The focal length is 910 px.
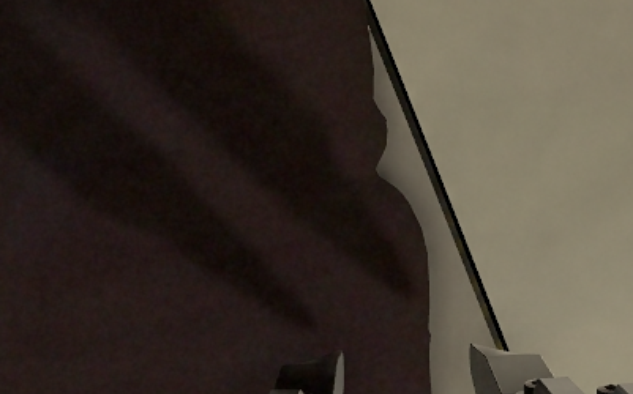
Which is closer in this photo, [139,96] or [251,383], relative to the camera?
[139,96]

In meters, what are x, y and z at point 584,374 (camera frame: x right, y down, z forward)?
(0.074, 0.049, 0.245)

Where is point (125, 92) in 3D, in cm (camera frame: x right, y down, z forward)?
(-4.5, -2.5, 22.1)

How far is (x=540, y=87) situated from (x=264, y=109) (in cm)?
6.8

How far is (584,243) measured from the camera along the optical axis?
0.767 feet

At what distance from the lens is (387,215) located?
23.4 centimetres

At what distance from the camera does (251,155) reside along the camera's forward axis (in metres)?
0.227

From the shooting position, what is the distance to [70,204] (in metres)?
0.232

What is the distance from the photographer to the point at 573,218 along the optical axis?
9.14 inches

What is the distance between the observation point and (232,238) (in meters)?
0.233

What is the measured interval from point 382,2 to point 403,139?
0.035 m

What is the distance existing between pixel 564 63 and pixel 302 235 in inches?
3.06

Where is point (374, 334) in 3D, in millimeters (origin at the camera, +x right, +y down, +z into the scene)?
(16, 37, 242)

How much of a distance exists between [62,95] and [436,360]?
120 mm

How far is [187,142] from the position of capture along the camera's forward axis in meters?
0.225

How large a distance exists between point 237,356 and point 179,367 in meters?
0.016

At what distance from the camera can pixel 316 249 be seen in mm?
233

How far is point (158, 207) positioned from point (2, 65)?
0.049 meters

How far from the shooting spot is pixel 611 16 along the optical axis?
0.711 ft
